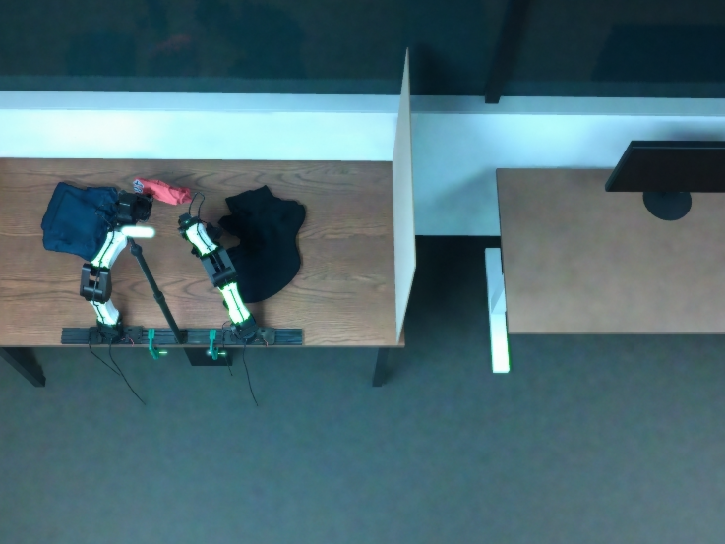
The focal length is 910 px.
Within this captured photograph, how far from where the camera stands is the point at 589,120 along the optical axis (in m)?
3.498

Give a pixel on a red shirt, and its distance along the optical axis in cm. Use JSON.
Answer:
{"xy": [162, 188], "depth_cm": 341.4}

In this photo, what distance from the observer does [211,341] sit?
134.04 inches

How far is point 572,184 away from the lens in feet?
12.334

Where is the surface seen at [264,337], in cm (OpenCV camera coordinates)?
(-37.2, 24.9, 342.6)

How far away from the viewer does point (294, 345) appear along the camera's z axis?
136.05 inches

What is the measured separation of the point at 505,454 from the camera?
406.3 centimetres

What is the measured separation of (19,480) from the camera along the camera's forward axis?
394.8cm

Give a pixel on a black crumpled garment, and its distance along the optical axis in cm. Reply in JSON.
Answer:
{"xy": [272, 267], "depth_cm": 354.2}

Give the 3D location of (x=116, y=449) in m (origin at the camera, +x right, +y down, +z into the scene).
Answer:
(-1.090, 0.785, 4.014)

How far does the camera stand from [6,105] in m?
3.370

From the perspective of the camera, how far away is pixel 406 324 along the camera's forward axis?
4.284 meters

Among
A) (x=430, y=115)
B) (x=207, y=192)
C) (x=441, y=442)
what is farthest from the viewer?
(x=441, y=442)

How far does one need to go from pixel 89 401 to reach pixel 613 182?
97.16 inches

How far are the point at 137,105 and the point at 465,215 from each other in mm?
1635

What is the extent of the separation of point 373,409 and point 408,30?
70.25 inches

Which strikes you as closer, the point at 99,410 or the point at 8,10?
the point at 8,10

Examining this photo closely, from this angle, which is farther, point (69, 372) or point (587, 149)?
point (69, 372)

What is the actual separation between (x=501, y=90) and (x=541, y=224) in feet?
2.016
